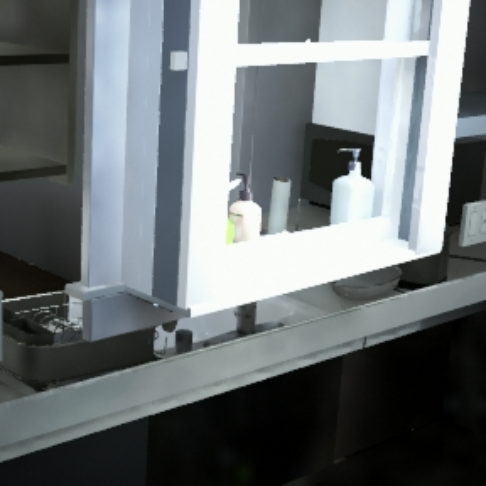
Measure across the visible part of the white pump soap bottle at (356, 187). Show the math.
Actual span: about 9.6 cm
Opposite edges: (332, 187), (374, 187)
Span in pixels = 374 - 332 = 42 px
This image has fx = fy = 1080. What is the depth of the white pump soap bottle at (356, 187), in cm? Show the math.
Depth = focal length * actual span / span in pixels = 1080 * 9.6 / 42 = 246.9 cm
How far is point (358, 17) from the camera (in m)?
2.709
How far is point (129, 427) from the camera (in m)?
2.259
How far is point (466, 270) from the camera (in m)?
3.263
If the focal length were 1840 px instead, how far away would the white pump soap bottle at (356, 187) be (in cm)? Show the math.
Depth = focal length * actual span / span in pixels = 1840 * 9.6 / 42 = 420.6 cm
